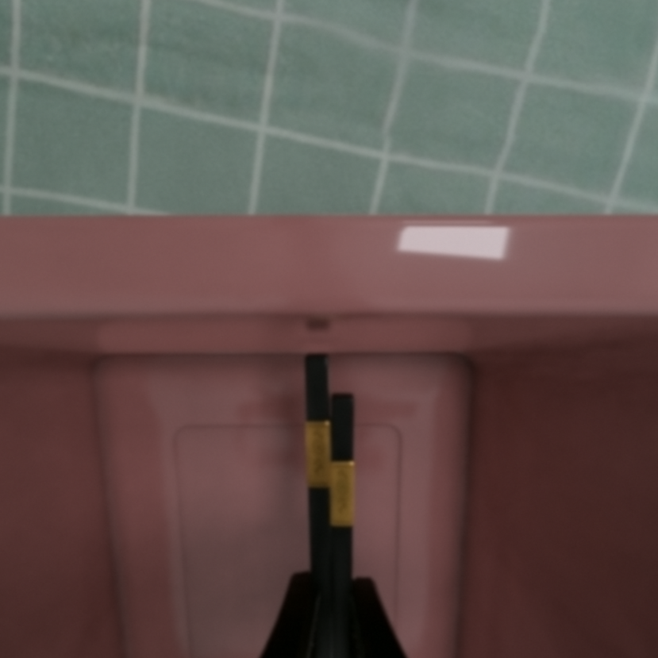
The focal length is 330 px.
Estimate the distance between the camera and pixel (420, 381). Answer in cm. Approx. 13.6 centimeters
what's the real distance pixel (452, 493) to pixel (554, 372)
Answer in cm. Approx. 7.5 centimeters
What's the camera depth reading for pixel (113, 116)? Answer in cm. Approx. 12.6 centimeters
Guess how far pixel (452, 493) is from the lens. Answer in cm. Approx. 14.4 centimeters
I need to know: is pixel (16, 51) nearer the camera than pixel (453, 597) is? True or false? True
i need the depth for pixel (332, 542)
Answer in cm. Approx. 9.0 centimeters
